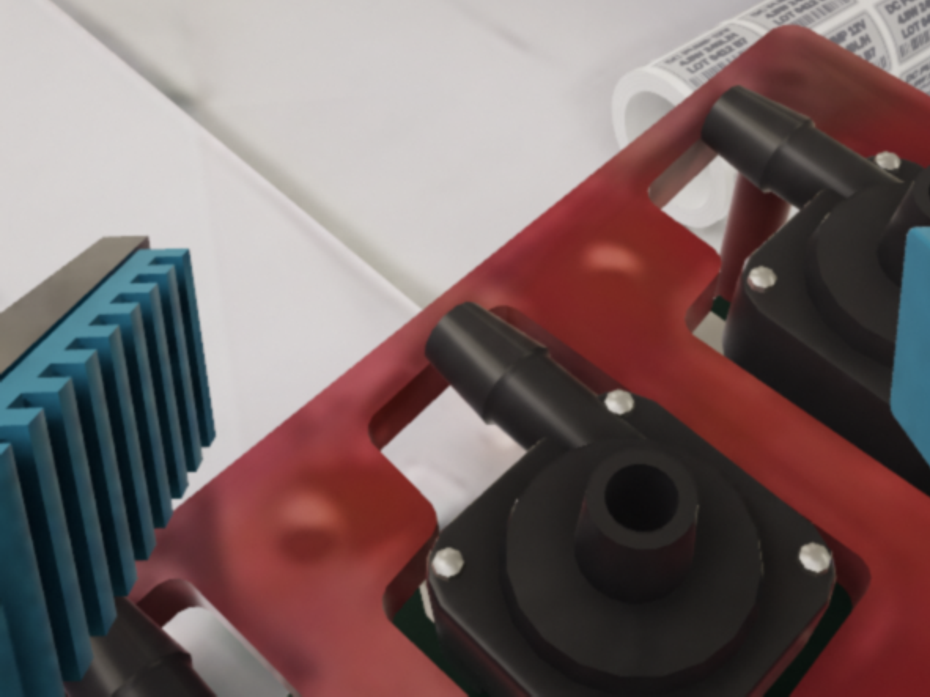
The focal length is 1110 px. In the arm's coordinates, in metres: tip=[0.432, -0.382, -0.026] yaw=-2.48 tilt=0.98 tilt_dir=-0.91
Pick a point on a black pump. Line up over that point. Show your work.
Black pump: pixel (693, 609)
Where the gripper would land: (542, 570)
Gap right in the picture ~ 0.017 m
Gap up in the picture ~ -0.004 m
Picture right, in the arm's axes = (cos(yaw), sin(yaw)) = (cos(-2.48), sin(-2.48)) = (-0.789, -0.614)
Picture up, in the arm's axes = (-sin(yaw), cos(yaw)) = (0.614, -0.789)
Move = gap right * picture right + gap up * picture up = 0.017 * (-0.789, -0.614) + (-0.004) * (0.614, -0.789) = (-0.016, -0.007) m
New position = tip + move = (0.432, -0.382) + (-0.016, -0.007) = (0.416, -0.389) m
Distance to move = sqrt((-0.016)**2 + (-0.007)**2) = 0.017 m
Lined up already (within 0.02 m)? 0.017 < 0.02, so yes
